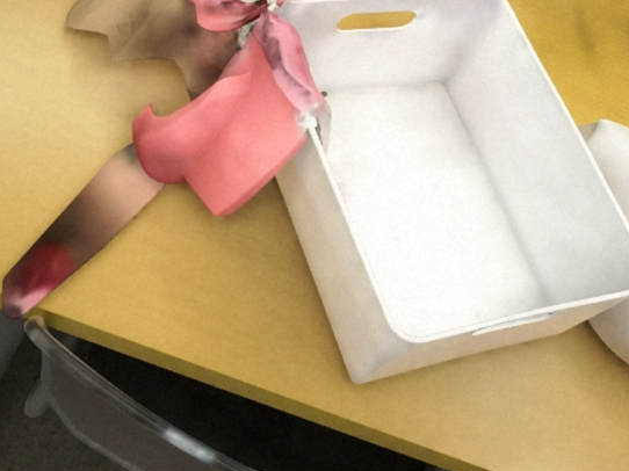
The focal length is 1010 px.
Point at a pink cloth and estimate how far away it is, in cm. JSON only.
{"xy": [223, 167], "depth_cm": 97.5}
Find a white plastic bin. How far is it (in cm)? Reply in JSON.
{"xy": [535, 246], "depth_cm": 110.6}
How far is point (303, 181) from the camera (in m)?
0.971
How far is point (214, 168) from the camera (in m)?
0.981
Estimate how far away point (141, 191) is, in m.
0.989
